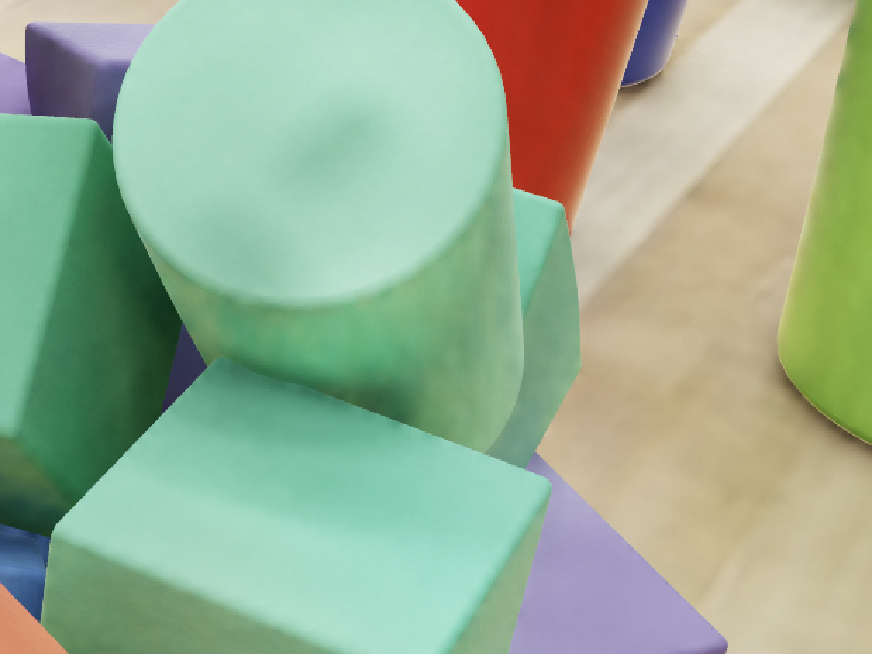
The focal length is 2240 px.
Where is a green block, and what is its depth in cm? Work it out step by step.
Pixel: (335, 123)
Endpoints: (132, 220), (512, 192)
Size in pixels = √((512 - 132)² + (220 - 192)²) = 381 px
True size ≈ 3.6 cm
Depth = focal length · true size / size in pixels = 2240 · 3.6 / 381 = 21.2 cm
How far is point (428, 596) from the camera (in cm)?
20.1
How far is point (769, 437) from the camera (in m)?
0.416
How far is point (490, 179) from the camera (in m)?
0.207
